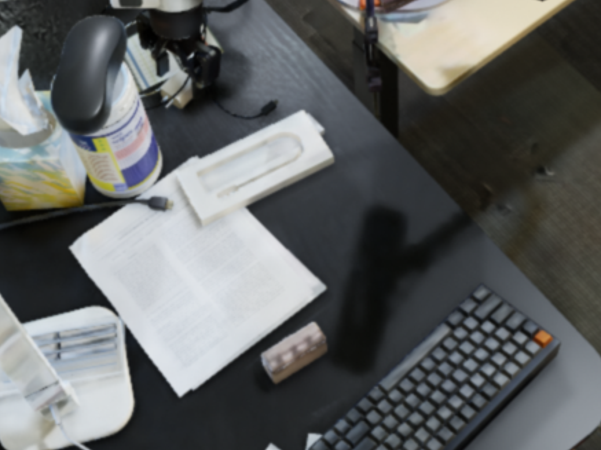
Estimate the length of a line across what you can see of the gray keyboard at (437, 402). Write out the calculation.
Physical size ≈ 12.5 cm
Endpoints: (398, 363), (474, 439)
Apparent size = √((474 - 398)² + (439 - 363)²) = 107 px
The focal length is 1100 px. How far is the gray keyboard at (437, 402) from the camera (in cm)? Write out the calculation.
Depth = focal length × physical size / apparent size = 1100 × 12.5 / 107 = 128.5 cm
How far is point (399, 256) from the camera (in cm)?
145.2
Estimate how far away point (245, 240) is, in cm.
148.6
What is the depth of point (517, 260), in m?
2.215
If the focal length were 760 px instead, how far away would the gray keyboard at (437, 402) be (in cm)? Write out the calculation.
Depth = focal length × physical size / apparent size = 760 × 12.5 / 107 = 88.8 cm
